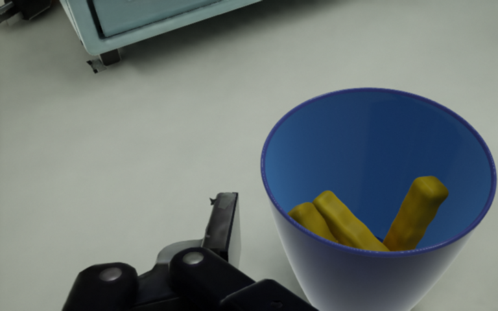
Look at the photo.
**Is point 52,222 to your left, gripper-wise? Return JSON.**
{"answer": true}

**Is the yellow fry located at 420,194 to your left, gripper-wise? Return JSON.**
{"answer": false}

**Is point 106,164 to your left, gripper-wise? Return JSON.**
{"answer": true}

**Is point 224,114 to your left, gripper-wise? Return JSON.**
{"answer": true}

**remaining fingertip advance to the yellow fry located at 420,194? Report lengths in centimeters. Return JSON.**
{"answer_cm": 1.8}

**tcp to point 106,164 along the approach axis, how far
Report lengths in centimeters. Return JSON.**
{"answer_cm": 11.0}

